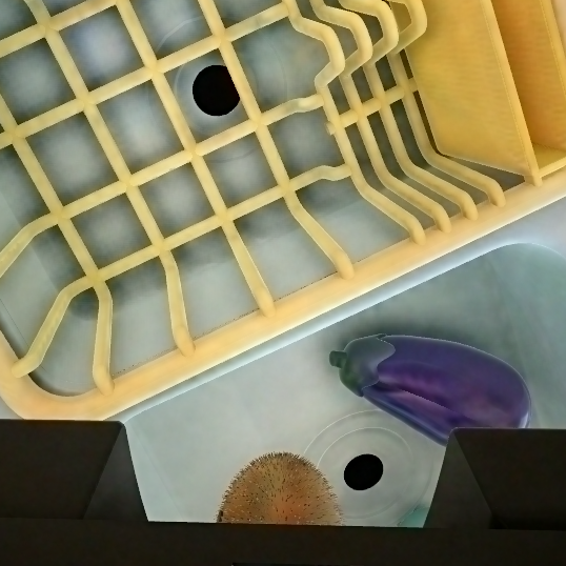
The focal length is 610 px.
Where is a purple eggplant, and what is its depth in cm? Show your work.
Location: (390, 367)
Endpoints: (410, 427), (452, 341)
Span in pixels = sqrt((452 - 410)^2 + (427 - 341)^2) = 96 px
True span ≈ 3.6 cm
Distance from the camera = focal length * true span / span in pixels = 610 * 3.6 / 96 = 22.9 cm
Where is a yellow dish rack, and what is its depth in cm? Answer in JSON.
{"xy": [496, 67], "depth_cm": 16.3}
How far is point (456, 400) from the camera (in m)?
0.218
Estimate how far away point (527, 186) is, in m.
0.172
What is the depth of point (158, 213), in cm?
21.9
